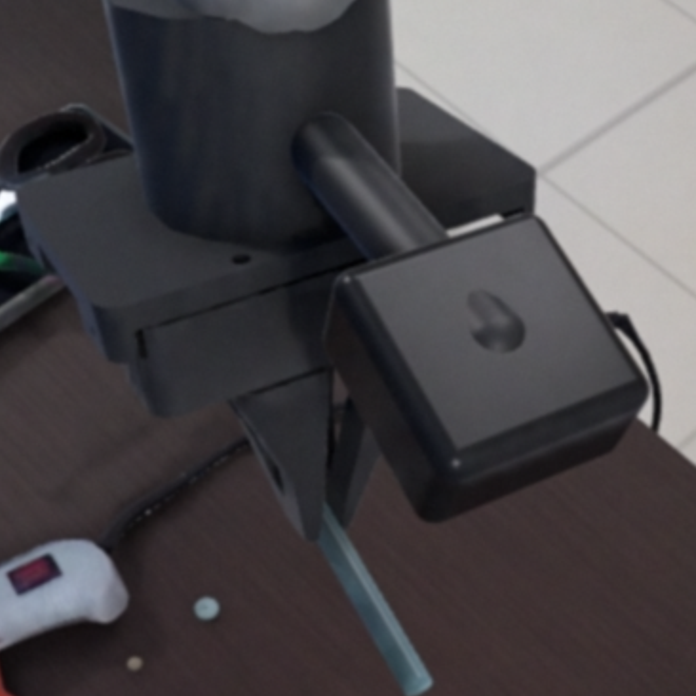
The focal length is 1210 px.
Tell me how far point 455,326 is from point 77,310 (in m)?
0.33

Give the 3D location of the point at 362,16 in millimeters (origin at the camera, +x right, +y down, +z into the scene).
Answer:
(3, -63, 240)

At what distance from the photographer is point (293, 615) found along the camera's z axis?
1.373 ft

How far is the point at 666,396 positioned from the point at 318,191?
1222 mm

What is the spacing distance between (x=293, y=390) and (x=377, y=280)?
65mm

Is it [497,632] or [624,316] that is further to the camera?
[624,316]

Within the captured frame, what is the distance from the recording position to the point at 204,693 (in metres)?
0.40

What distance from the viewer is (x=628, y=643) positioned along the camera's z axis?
0.41 metres

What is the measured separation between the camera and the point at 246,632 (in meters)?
0.41

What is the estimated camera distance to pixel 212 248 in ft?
0.83

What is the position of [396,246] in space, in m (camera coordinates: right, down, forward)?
(0.009, -0.017, 0.215)

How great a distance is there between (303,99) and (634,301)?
129.2cm

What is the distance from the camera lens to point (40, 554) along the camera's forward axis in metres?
0.41

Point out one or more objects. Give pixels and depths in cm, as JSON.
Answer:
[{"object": "translucent rod", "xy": [360, 590], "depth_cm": 31.1}]

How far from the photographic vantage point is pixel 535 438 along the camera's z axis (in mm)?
191

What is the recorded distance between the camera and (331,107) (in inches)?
9.54
